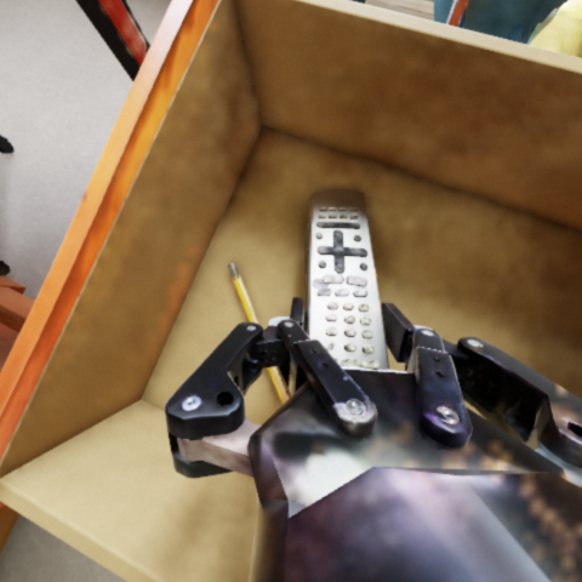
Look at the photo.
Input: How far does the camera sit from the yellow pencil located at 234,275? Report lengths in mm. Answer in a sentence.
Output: The distance between the lens and the yellow pencil located at 234,275 is 226mm.
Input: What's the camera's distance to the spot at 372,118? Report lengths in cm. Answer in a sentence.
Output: The z-distance from the camera to the spot at 372,118 is 18.8cm.
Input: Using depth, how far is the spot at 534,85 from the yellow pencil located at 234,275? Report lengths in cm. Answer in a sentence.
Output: Measured point to point, the spot at 534,85 and the yellow pencil located at 234,275 are 23.5cm apart.
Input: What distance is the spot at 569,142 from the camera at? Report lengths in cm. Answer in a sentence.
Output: From the viewpoint of this photo, the spot at 569,142 is 15.3cm away.
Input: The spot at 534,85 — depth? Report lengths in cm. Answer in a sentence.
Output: The distance from the camera to the spot at 534,85 is 13.1cm.
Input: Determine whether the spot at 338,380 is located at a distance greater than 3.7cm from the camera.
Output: yep
